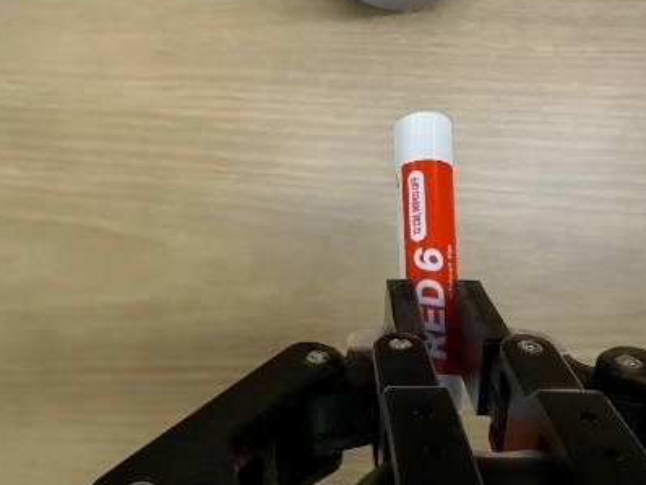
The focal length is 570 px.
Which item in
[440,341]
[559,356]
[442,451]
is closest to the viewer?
[442,451]

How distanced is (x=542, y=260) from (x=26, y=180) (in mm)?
265

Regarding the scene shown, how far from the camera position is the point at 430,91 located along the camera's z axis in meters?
0.287

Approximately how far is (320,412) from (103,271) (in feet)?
0.677

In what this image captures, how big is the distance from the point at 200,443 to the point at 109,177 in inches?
8.88

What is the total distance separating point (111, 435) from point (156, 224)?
0.366 ft

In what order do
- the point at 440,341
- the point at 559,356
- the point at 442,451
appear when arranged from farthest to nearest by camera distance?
the point at 440,341, the point at 559,356, the point at 442,451

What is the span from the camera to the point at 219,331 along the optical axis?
0.939ft

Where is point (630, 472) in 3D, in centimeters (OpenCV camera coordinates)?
(4.4, 3.3, 8.1)

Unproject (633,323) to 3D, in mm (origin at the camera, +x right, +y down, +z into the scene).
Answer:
(153, 40, 283)

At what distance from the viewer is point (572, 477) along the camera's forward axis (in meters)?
0.084

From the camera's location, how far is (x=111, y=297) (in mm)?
287

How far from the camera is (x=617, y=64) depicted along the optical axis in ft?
0.937

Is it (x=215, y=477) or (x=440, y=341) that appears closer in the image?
(x=215, y=477)

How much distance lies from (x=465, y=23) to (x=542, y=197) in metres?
0.094

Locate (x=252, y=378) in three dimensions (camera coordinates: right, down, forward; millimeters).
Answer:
(-14, 27, 110)

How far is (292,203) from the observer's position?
0.941 ft

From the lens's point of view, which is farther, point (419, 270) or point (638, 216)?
point (638, 216)

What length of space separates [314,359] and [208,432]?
3.0 centimetres

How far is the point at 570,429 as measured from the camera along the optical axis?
3.55 inches

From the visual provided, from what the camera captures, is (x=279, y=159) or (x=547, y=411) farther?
(x=279, y=159)

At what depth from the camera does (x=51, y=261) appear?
0.288 m

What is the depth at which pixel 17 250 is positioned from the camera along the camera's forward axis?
11.35 inches
